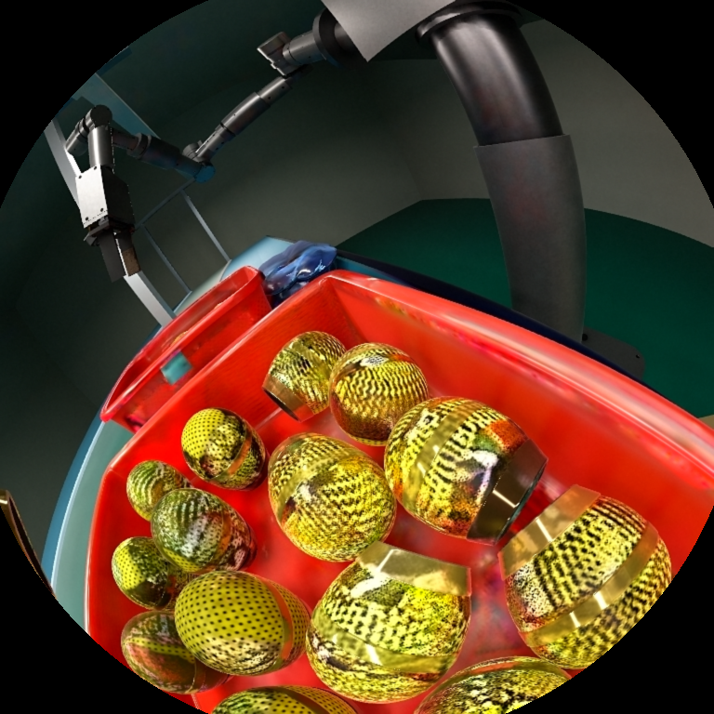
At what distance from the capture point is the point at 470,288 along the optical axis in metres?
1.492

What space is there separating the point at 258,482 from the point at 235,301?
0.729 ft

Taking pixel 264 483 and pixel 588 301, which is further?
pixel 588 301

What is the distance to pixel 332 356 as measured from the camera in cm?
17.5

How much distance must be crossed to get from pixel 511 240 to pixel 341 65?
45.1 centimetres

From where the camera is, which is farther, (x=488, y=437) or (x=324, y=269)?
(x=324, y=269)

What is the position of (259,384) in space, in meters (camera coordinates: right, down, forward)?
(-0.081, 0.023, 0.210)

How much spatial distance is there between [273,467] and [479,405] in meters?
0.091

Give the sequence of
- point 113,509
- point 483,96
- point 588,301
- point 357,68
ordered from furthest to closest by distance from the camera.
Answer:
point 588,301, point 357,68, point 483,96, point 113,509

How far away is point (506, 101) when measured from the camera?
0.177 metres

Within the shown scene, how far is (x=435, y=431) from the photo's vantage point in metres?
0.084

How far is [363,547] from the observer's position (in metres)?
0.084

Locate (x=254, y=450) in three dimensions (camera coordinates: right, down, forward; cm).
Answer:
(-6.8, 6.2, 16.0)

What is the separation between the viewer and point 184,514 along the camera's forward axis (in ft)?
0.325

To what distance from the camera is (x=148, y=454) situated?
7.09 inches

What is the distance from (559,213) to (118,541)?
595 mm

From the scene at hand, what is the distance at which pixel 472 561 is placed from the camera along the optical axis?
0.084 meters
